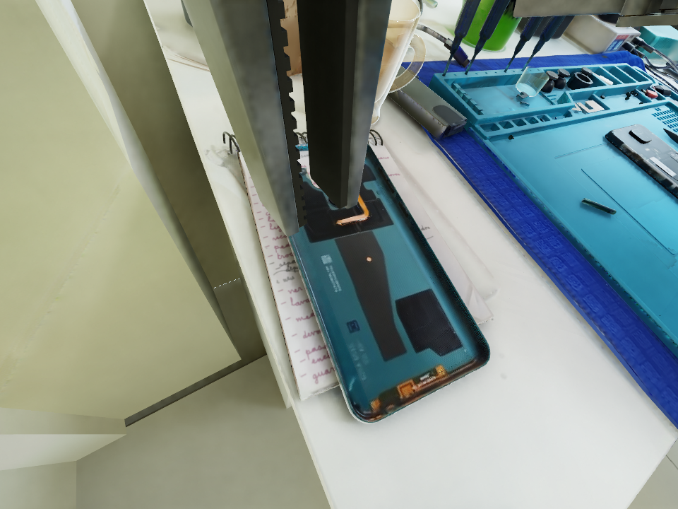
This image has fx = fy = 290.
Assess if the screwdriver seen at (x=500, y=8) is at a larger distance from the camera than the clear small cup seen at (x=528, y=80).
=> no
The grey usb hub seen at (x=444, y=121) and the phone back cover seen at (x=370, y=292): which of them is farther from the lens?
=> Farther: the grey usb hub
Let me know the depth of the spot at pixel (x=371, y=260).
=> 162 millimeters.
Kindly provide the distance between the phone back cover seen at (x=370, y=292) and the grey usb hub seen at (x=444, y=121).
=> Close to 166 millimeters.
